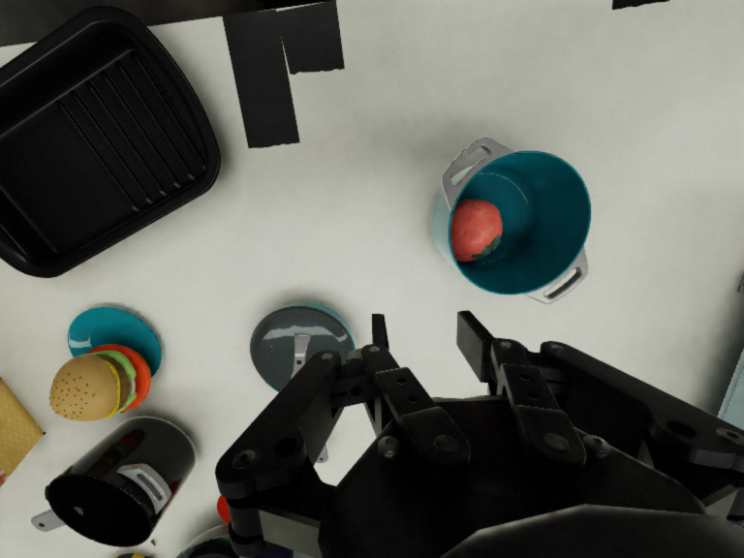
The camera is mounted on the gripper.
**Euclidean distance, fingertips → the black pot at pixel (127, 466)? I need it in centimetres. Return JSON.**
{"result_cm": 34.6}

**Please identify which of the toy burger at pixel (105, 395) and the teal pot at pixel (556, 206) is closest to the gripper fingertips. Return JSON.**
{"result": "teal pot"}

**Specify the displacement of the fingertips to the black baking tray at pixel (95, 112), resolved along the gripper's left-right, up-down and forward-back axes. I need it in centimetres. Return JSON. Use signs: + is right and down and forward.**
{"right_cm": -28.3, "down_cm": -14.9, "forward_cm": 15.1}

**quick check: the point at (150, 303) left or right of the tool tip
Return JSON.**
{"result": "left"}

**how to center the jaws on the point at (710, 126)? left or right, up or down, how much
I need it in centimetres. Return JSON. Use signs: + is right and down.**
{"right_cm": 30.7, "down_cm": -14.0}

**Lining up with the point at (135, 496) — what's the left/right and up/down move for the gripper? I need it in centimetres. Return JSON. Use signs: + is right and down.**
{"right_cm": -26.3, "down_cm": 21.3}

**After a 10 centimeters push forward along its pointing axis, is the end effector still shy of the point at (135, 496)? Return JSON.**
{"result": false}

